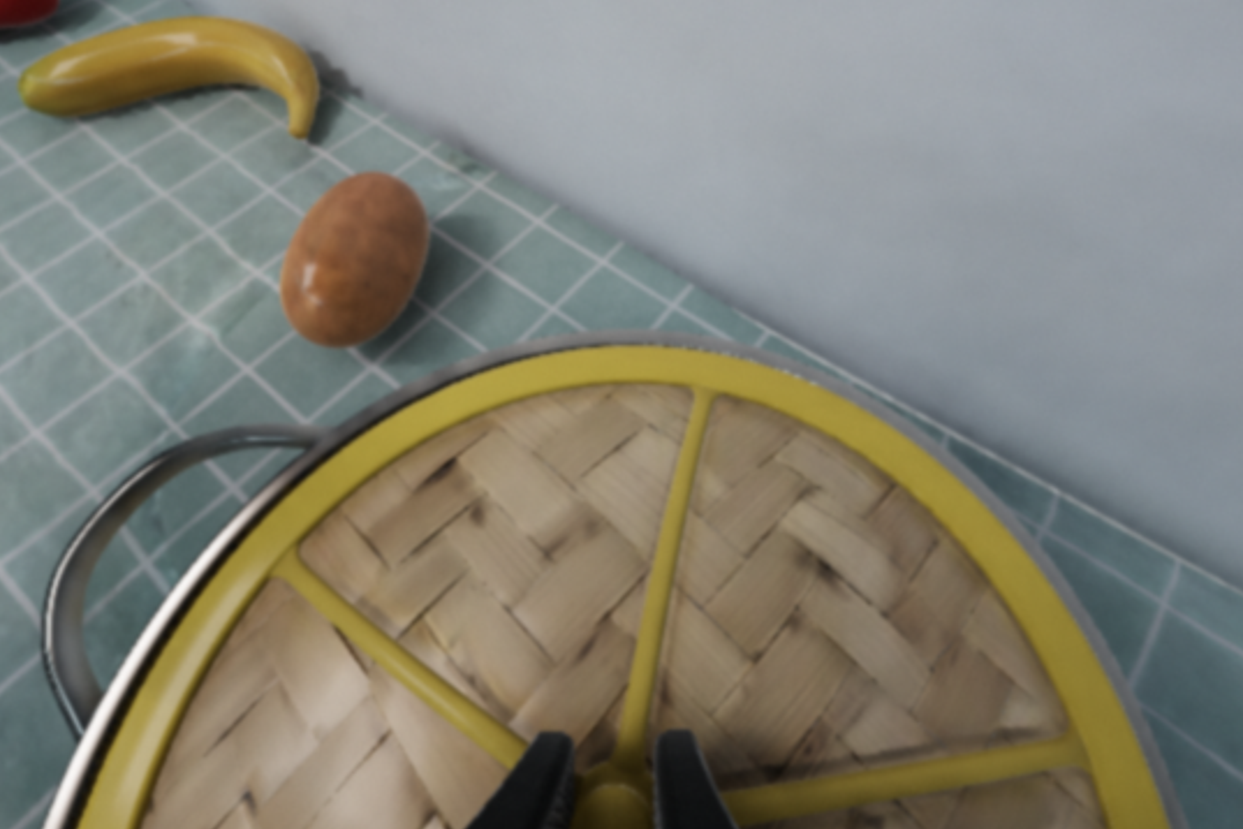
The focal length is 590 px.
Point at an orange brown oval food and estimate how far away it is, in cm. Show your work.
Location: (348, 265)
Edges: (313, 342), (396, 176)
Span in the image = √((396 − 313)² + (342 − 176)²) = 186 px
Physical span ≈ 8.9 cm
Depth = focal length × physical span / span in the image = 590 × 8.9 / 186 = 28.2 cm
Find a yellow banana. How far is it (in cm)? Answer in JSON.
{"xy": [133, 70], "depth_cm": 36.6}
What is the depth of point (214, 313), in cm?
30.6
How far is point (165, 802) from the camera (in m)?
0.119
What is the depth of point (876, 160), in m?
0.204
